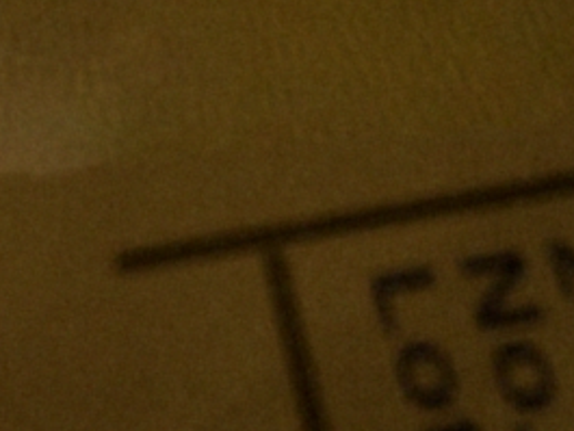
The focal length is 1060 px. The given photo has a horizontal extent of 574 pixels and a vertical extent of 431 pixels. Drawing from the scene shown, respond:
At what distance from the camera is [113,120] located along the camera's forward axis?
0.125 metres

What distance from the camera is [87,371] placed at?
0.111 metres

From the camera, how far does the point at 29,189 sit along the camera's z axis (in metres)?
0.120

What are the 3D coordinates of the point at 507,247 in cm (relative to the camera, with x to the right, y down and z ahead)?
(2.4, 0.4, 12.0)

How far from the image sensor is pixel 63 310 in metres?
0.114

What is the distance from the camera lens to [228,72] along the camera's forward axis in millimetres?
128

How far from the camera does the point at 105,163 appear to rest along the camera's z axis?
0.122m

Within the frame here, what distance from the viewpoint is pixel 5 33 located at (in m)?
0.129

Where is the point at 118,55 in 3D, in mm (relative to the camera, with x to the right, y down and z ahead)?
(-21, -20, 129)

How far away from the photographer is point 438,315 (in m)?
0.116

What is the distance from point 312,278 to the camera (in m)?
0.117
